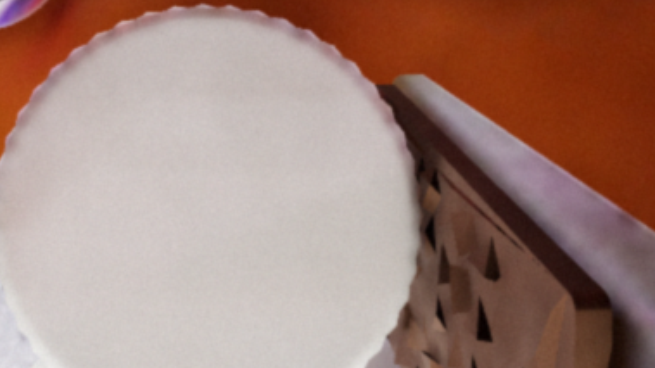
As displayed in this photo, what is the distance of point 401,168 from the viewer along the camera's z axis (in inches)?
2.48

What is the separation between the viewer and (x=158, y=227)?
0.196 feet

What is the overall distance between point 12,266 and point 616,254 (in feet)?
0.14

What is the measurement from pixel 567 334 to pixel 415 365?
31 millimetres

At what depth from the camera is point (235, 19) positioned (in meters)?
0.06

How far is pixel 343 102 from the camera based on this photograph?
0.205 feet

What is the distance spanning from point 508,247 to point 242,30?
2.8 cm

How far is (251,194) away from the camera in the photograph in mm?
61

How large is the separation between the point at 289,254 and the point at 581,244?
2.3 centimetres

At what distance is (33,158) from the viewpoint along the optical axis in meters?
0.06

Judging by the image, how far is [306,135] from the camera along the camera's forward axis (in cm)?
6.2

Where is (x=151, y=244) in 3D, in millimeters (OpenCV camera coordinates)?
(-15, 5, 59)

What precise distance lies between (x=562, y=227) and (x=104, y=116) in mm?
35

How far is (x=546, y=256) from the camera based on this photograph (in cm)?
4.6

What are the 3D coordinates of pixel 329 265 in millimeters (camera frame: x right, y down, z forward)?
(0, 7, 62)

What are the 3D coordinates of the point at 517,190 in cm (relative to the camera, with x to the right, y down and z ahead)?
(1.3, 0.0, 5.5)

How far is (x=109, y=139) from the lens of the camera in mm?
59
